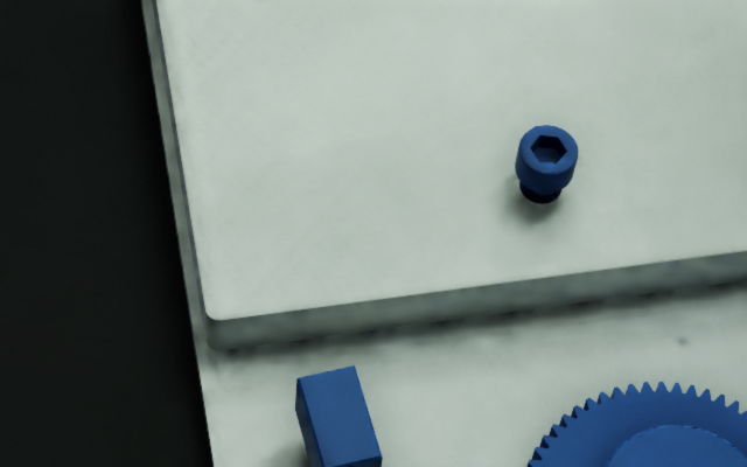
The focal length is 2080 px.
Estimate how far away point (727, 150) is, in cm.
45.7
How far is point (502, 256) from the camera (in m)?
0.440
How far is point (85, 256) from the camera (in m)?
0.457
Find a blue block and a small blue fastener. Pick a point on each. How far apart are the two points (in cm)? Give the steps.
Blue block: at (342, 406), depth ≈ 40.7 cm
Small blue fastener: at (542, 160), depth ≈ 44.1 cm
Gap across the image ≈ 6.5 cm
Depth gap = 44.1 − 40.7 = 3.4 cm
Distance = √(gap across the image² + depth gap²) = √(6.5² + 3.4²) = 7.3 cm
